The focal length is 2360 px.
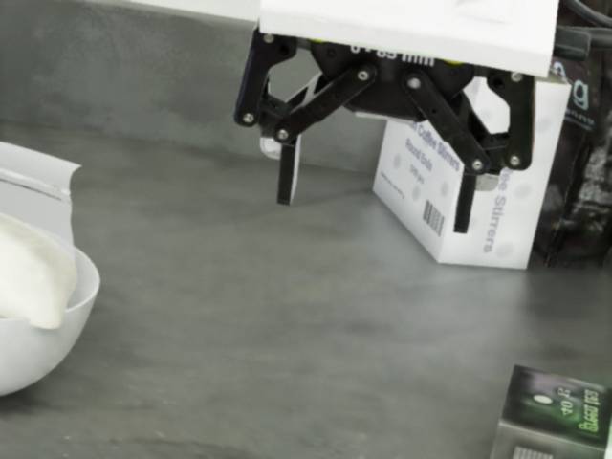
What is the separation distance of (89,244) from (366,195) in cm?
28.8

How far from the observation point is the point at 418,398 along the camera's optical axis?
4.732ft

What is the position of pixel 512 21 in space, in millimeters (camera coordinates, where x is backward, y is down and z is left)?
(-1056, -93, -92)

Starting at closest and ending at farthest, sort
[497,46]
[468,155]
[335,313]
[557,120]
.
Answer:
[497,46] < [468,155] < [335,313] < [557,120]

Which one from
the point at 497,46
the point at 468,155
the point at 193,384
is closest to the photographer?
the point at 497,46

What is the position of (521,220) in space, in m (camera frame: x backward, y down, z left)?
(-1.686, -0.006, -0.154)

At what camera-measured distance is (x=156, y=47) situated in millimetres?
1783

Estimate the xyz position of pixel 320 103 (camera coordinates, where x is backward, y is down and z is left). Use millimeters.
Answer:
(-1179, -63, -7)

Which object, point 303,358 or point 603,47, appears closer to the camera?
point 603,47

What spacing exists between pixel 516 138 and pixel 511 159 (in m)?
0.013

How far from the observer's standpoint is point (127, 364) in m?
1.402

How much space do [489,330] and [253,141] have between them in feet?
1.063

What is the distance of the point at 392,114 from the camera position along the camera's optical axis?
1.184 metres

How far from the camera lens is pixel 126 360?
1408 millimetres

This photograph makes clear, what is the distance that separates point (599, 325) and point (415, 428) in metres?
0.270

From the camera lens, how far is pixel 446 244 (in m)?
1.674

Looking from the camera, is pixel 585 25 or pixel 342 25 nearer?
pixel 342 25

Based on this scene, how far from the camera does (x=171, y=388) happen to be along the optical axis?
1.382 m

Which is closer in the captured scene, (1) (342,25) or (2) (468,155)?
(1) (342,25)

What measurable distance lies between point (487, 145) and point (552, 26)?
14.2 cm

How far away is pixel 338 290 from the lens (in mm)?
1588

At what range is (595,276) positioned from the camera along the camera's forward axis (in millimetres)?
1719
